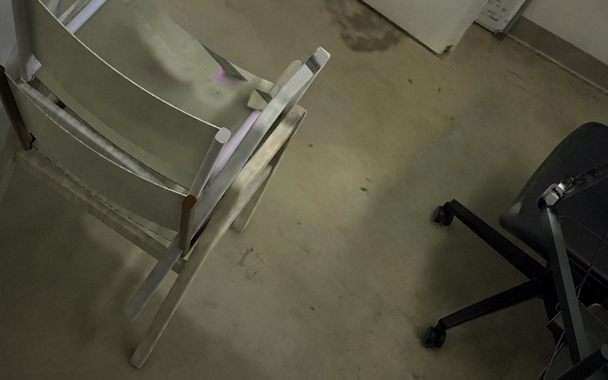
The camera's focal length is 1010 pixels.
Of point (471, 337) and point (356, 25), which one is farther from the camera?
Point (356, 25) is farther.

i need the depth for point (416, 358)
It's roughly 9.0ft from the lens.

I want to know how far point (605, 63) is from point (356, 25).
~2.9ft

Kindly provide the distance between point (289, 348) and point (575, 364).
Best guess: 3.9ft.

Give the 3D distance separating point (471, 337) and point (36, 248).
Roughly 4.0ft in a straight line.

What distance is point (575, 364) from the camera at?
5.2ft, roughly.

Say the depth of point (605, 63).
The camera is 11.5ft from point (605, 63).

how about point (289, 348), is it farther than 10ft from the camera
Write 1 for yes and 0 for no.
0

